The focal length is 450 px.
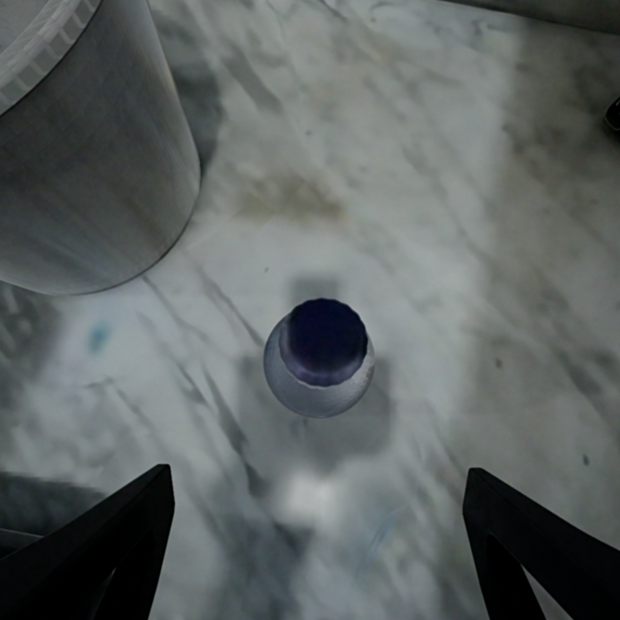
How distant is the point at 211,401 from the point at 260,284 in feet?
0.36

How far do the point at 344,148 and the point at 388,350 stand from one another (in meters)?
0.20

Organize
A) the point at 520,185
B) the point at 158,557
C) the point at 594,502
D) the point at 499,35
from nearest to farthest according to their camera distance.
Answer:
the point at 158,557
the point at 594,502
the point at 520,185
the point at 499,35

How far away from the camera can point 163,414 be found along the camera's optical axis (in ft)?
1.22

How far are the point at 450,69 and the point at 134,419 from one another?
444 millimetres

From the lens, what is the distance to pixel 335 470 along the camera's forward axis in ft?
1.19

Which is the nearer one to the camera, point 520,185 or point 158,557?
point 158,557

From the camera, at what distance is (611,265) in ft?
1.32

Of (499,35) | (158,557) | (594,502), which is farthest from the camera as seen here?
(499,35)

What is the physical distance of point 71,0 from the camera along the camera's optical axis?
0.567 feet

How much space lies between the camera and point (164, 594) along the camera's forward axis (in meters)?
0.34

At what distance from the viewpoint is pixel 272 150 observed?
427mm

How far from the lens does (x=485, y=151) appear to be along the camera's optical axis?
1.402 ft

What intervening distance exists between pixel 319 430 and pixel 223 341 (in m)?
0.11

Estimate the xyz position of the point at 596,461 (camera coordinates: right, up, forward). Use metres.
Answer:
(0.234, -0.124, 0.366)

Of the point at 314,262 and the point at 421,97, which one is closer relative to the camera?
the point at 314,262

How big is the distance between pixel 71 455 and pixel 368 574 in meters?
0.26

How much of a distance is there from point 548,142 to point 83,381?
0.48m

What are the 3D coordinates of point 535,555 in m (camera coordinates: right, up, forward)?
(0.039, -0.042, 0.077)

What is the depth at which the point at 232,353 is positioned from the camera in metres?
0.38

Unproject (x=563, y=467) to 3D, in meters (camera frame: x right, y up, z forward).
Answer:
(0.207, -0.129, 0.365)

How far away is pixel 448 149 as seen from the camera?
16.83 inches
